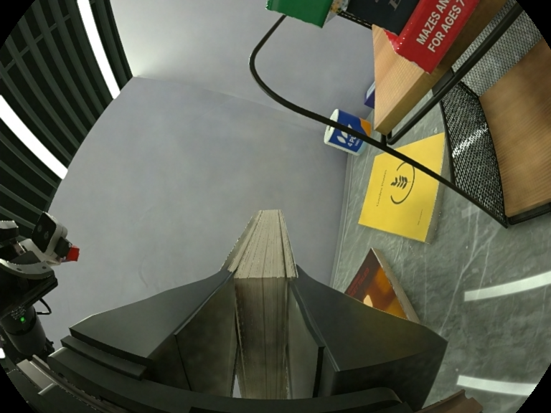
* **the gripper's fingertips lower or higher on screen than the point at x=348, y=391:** higher
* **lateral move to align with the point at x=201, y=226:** left 17.6 cm
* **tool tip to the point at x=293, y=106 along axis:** 0.5 cm
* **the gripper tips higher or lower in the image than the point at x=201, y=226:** lower
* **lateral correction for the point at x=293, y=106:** right 1.5 cm
